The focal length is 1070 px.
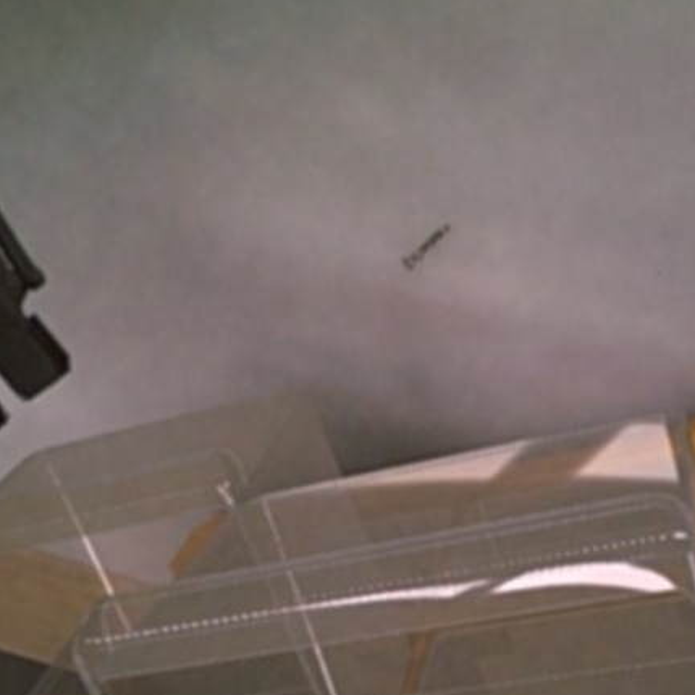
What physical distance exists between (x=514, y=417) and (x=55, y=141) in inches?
9.21

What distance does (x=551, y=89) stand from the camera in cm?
41.8

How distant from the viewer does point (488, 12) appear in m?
0.413

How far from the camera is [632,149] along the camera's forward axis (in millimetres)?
420

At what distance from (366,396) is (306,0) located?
171 mm

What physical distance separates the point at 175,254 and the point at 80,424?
10.8 centimetres

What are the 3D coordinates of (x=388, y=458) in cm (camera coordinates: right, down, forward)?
(1.9, 5.2, 50.0)

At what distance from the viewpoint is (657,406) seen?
0.458 metres

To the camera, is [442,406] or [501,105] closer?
[501,105]

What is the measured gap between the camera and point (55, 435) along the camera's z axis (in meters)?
0.540

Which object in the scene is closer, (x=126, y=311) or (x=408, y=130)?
(x=408, y=130)

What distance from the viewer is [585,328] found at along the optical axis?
0.453 metres

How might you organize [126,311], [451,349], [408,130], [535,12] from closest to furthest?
[535,12], [408,130], [451,349], [126,311]

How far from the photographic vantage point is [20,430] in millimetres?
544

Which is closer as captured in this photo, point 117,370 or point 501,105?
point 501,105

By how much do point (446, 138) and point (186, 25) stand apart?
11.4cm

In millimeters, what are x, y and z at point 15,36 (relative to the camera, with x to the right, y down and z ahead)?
(-138, -129, 463)

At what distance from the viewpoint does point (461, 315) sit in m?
0.464

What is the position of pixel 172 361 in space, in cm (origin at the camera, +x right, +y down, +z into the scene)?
(-8.2, 0.7, 50.7)

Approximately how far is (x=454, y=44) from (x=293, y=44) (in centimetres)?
6.5

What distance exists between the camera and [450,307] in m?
0.464

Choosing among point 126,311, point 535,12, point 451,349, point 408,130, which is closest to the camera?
point 535,12

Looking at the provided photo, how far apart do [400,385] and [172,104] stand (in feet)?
0.508
